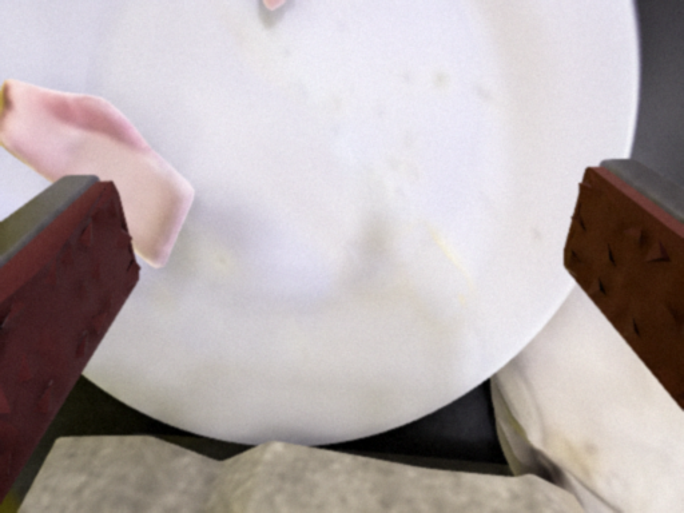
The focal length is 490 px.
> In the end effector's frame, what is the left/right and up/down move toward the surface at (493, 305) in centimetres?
right 5.6, down 7.3
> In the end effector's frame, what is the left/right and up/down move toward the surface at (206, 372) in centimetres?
left 5.5, down 10.9
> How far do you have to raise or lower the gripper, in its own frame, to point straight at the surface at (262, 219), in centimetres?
down 5.6
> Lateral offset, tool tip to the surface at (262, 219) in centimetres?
left 3.2
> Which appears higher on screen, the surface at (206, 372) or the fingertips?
the fingertips
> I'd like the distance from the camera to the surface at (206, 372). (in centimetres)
20.0
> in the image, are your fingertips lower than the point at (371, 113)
yes
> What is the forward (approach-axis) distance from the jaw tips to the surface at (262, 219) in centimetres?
11.5
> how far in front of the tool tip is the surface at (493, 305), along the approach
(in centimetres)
7.8
